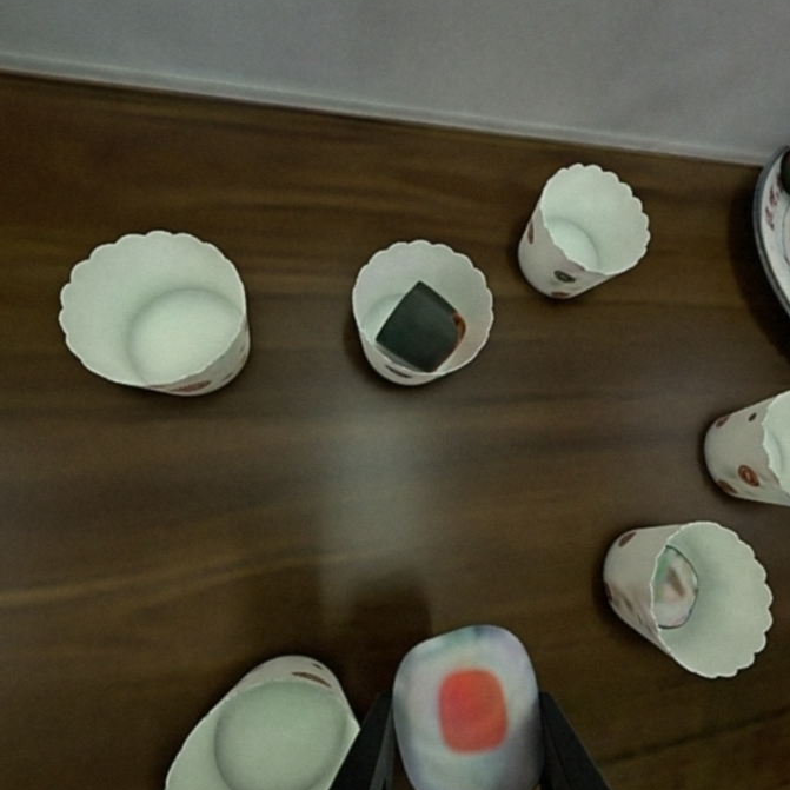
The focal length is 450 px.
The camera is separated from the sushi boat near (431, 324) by 7.1 inches.
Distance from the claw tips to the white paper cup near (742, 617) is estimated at 6.5 inches.
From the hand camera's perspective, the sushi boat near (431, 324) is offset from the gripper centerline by 2.9 inches up.
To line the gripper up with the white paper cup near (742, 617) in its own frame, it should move 5.1 inches to the right and 2.3 inches down.
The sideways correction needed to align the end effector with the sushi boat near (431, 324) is 0.4 inches to the left.
